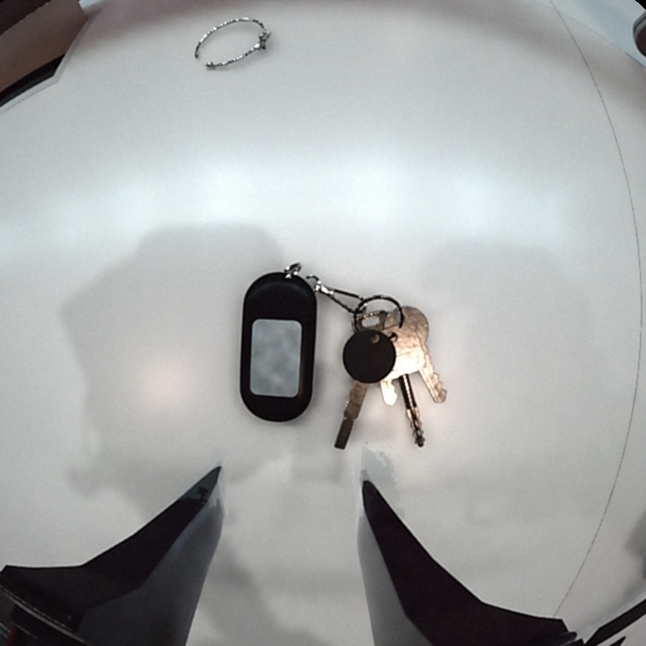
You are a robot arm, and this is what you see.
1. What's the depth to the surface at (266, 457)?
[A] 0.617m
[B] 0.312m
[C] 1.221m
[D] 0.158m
[D] 0.158m
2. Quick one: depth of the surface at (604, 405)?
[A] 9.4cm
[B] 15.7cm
[B] 15.7cm
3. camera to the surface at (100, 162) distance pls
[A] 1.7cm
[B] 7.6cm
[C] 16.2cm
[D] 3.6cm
[C] 16.2cm
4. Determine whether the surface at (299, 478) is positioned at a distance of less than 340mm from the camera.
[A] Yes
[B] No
[A] Yes
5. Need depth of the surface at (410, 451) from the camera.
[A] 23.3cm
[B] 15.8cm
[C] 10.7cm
[B] 15.8cm
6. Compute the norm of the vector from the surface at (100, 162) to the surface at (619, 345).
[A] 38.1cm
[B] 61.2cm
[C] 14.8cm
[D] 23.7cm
[A] 38.1cm
